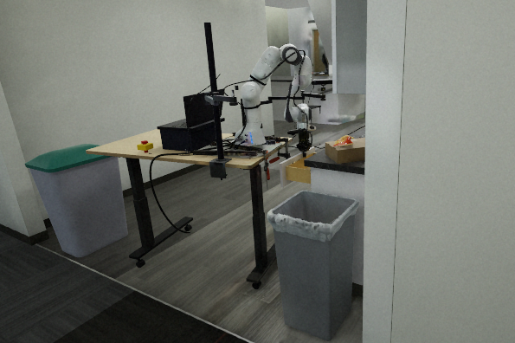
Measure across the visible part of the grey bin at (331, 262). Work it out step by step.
Real span ≈ 41.3 cm
Edges: (279, 285), (352, 276)
Apparent span = √((352 - 279)² + (285 - 276)²) = 74 px
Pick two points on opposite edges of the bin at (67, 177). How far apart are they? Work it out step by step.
Real span ≈ 84.9 cm
Edges: (65, 148), (107, 244)
Apparent span = √((107 - 65)² + (244 - 148)²) = 105 px
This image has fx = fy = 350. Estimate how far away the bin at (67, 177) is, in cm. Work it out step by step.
Depth = focal length · real span / apparent span = 350 · 84.9 / 105 = 283.0 cm
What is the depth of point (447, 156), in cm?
109.5
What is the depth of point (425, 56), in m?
1.04
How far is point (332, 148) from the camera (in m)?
2.06
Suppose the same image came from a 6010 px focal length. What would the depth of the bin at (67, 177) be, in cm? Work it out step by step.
Depth = focal length · real span / apparent span = 6010 · 84.9 / 105 = 4859.5 cm
